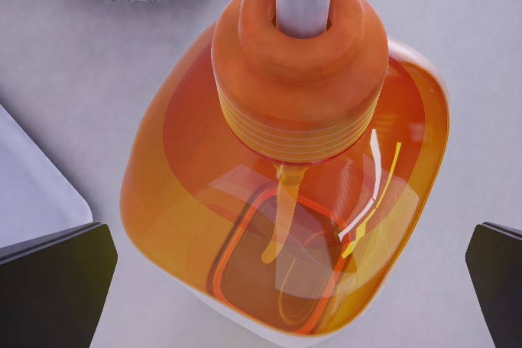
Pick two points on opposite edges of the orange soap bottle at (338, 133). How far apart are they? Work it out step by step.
Actual size ≈ 7.3 cm
Edges: (184, 52), (434, 184)
Apparent size = √((434 - 184)² + (184 - 52)²) = 283 px
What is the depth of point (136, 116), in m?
0.352
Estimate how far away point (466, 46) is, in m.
0.380
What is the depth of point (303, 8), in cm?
8.2
